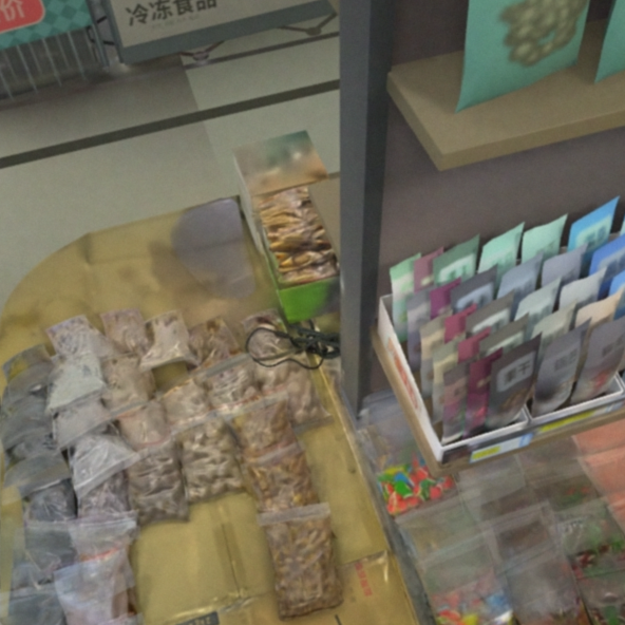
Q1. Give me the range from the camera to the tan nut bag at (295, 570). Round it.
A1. Roughly 1.2 meters.

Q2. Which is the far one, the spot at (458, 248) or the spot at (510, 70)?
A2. The spot at (458, 248) is the farther one.

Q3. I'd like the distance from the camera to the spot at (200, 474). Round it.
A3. About 1.4 meters.

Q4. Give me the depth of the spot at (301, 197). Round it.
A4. Estimated at 1.6 meters.

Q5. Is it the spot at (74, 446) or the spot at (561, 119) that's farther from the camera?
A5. The more distant is the spot at (74, 446).

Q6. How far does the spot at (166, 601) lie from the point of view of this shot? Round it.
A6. The depth is 1.3 meters.

